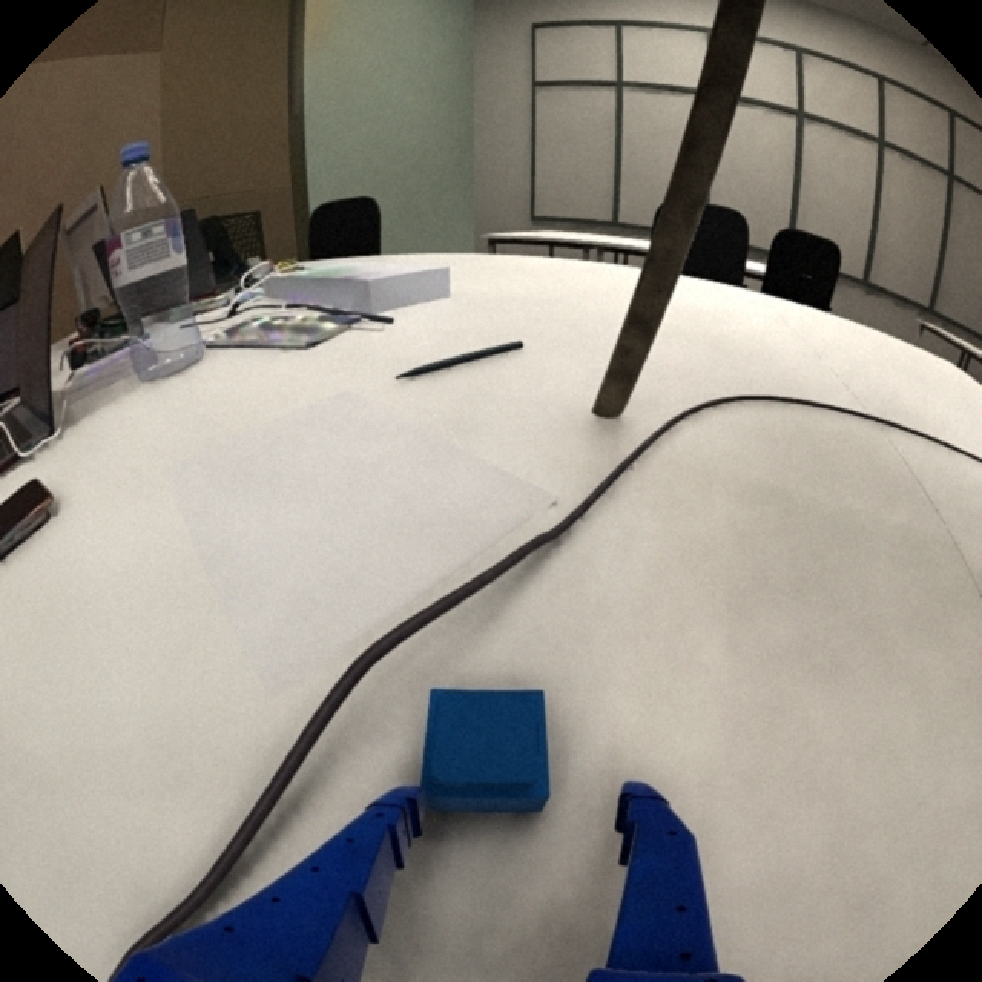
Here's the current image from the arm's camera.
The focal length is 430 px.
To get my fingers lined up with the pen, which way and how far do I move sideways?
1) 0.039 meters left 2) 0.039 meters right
1) 0.039 meters left
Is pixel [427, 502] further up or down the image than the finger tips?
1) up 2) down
1) up
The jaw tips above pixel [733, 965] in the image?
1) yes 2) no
1) yes
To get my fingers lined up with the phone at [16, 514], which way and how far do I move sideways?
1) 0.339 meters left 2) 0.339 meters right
1) 0.339 meters left
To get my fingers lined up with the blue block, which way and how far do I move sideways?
0.004 meters left
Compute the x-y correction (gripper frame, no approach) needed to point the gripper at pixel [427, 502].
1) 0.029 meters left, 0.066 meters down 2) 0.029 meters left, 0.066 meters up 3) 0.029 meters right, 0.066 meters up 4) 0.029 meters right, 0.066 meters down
2) 0.029 meters left, 0.066 meters up
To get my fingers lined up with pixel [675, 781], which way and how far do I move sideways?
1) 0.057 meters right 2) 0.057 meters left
1) 0.057 meters right
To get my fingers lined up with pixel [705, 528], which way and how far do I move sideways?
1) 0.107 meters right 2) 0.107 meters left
1) 0.107 meters right
